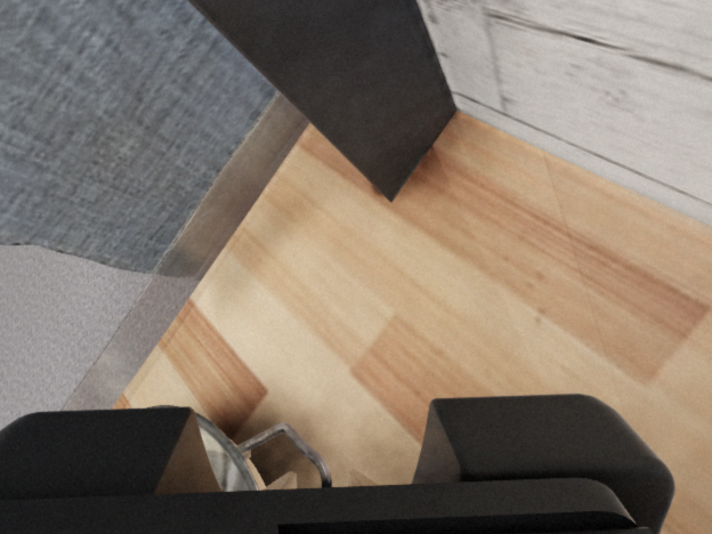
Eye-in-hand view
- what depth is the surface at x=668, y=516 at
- 12.6 cm.
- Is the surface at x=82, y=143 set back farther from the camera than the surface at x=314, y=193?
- No.
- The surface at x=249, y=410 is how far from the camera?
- 18.6 cm.
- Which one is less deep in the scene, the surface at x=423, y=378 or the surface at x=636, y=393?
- The surface at x=636, y=393.
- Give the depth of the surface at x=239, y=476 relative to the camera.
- 17.9 cm.
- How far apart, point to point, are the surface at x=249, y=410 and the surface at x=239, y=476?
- 2.6 cm.
